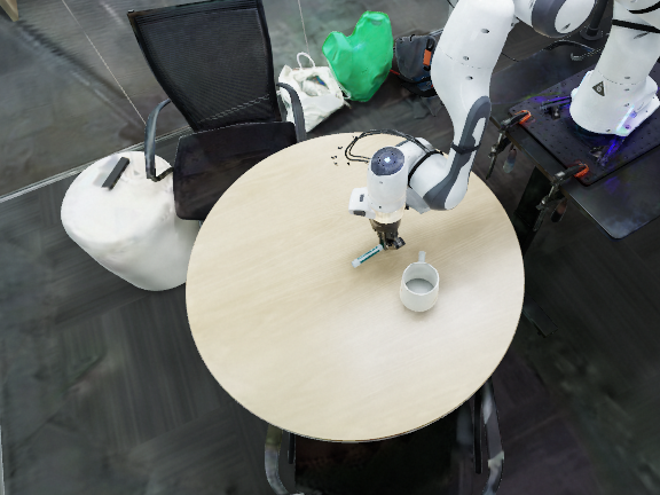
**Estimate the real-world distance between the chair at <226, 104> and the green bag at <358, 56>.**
~2.9 feet.

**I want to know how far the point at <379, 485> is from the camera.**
~4.0 feet.

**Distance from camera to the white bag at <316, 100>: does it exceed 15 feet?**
Nope.

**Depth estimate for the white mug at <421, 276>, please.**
~3.9 feet.

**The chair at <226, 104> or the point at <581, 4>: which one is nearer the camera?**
The point at <581, 4>.

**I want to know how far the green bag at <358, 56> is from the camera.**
~7.8 feet.

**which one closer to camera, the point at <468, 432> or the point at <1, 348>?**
The point at <468, 432>.

